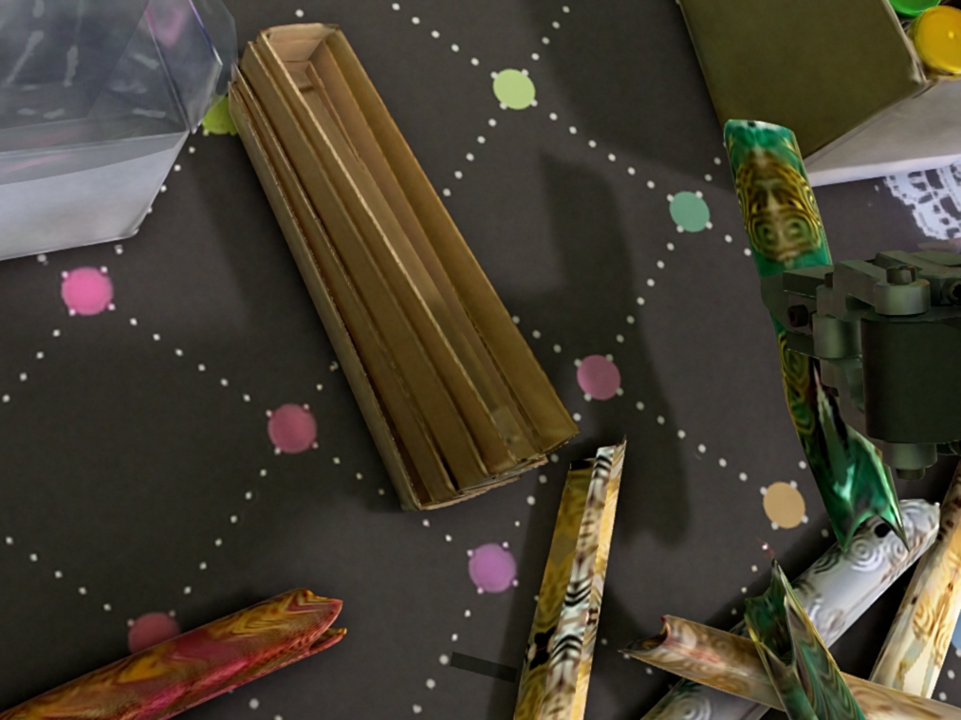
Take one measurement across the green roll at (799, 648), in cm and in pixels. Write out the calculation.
Physical size ≈ 1.6 cm
Edges: (765, 667), (820, 637)
Size in pixels = √((820 - 765)² + (667 - 637)²) = 63 px
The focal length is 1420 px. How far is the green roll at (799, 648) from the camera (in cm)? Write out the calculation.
Depth = focal length × physical size / size in pixels = 1420 × 1.6 / 63 = 36.1 cm
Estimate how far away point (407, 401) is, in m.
0.376
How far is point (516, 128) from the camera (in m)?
0.448
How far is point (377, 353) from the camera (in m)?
0.382
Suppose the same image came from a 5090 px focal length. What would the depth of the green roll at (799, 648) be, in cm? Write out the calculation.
Depth = focal length × physical size / size in pixels = 5090 × 1.6 / 63 = 129.3 cm
